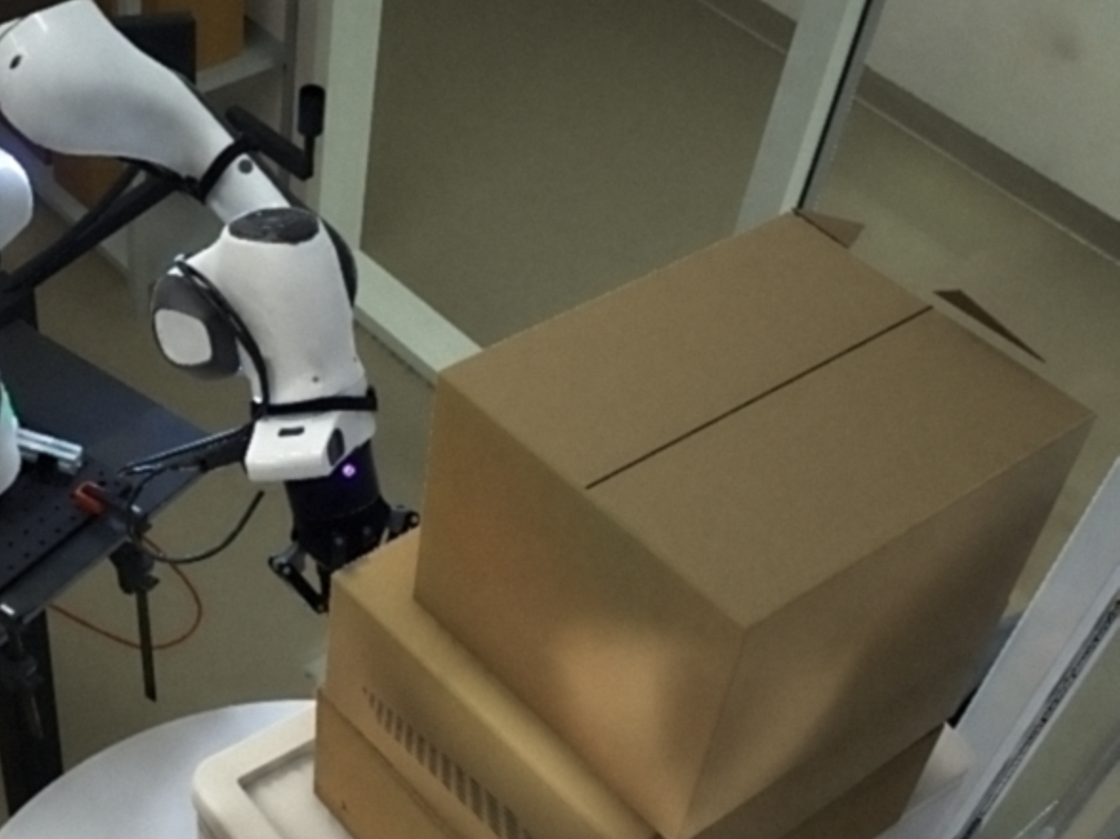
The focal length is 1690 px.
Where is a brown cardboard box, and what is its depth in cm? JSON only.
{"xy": [797, 562], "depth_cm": 75.6}
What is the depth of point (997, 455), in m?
0.816
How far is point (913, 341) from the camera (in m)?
0.873
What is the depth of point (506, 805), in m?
0.917
